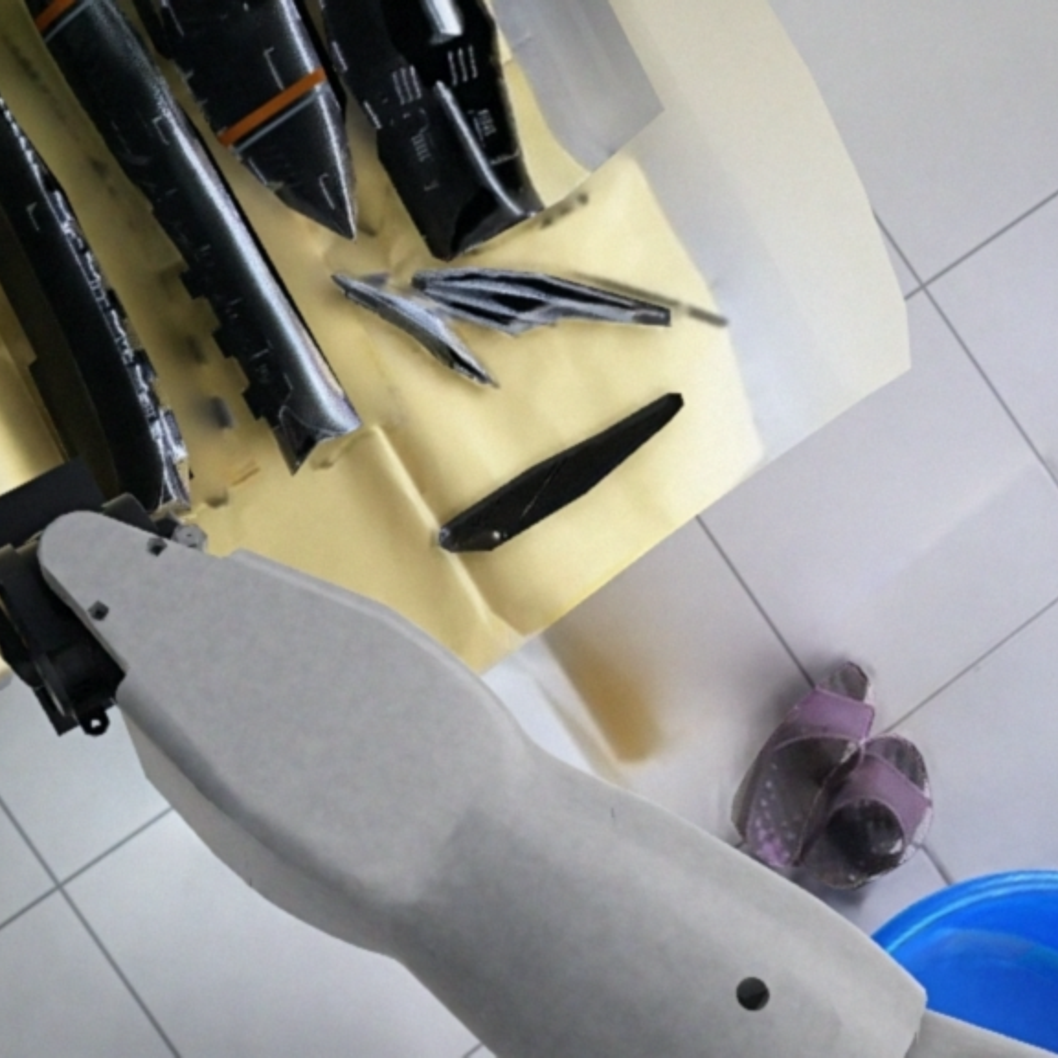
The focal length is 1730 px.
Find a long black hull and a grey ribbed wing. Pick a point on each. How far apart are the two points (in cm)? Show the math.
Long black hull: pixel (78, 335), depth ≈ 87.4 cm
Grey ribbed wing: pixel (518, 298), depth ≈ 97.9 cm
Gap across the image ≈ 22.3 cm
Depth gap = 97.9 - 87.4 = 10.5 cm
Total distance = √(gap across the image² + depth gap²) = √(22.3² + 10.5²) = 24.6 cm
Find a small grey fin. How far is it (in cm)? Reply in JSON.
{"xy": [392, 313], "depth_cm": 95.4}
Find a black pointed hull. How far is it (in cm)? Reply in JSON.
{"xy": [302, 151], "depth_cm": 91.5}
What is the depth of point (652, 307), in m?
1.010
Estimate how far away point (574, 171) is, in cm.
96.5
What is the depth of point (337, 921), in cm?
58.3
